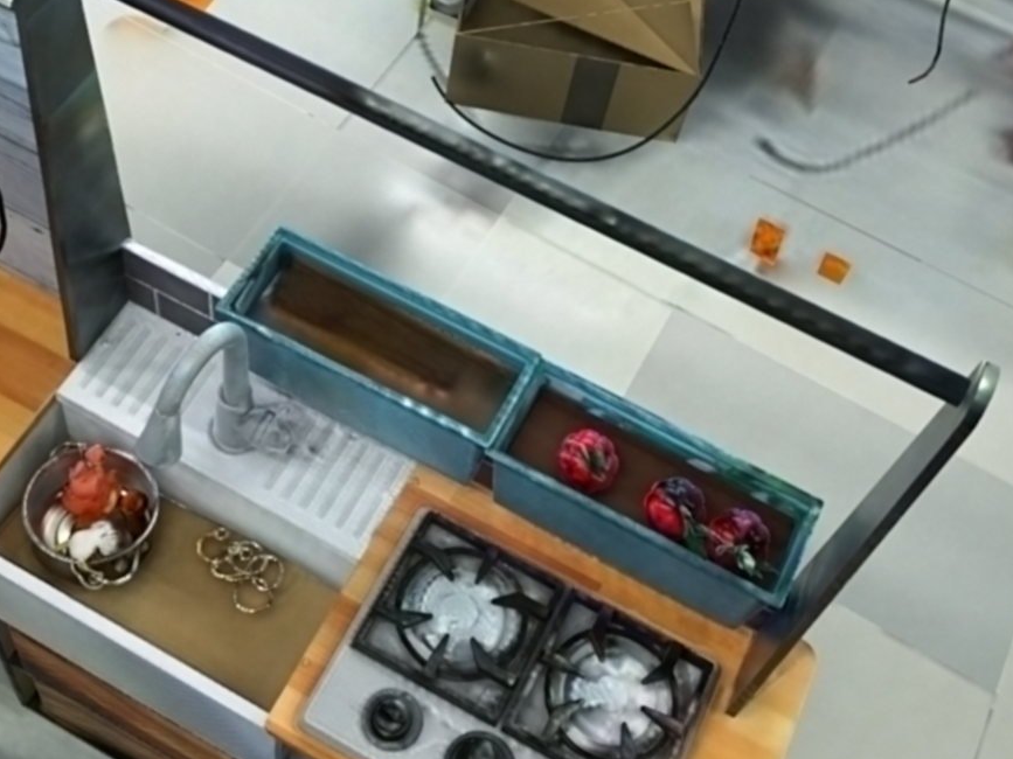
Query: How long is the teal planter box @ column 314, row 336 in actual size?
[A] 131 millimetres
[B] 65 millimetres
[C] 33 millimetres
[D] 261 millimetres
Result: [D]
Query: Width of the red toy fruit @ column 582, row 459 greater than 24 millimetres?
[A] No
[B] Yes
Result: [B]
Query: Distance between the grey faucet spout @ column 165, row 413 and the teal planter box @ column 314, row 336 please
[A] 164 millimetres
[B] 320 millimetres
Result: [A]
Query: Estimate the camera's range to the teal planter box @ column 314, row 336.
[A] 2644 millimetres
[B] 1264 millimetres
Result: [B]
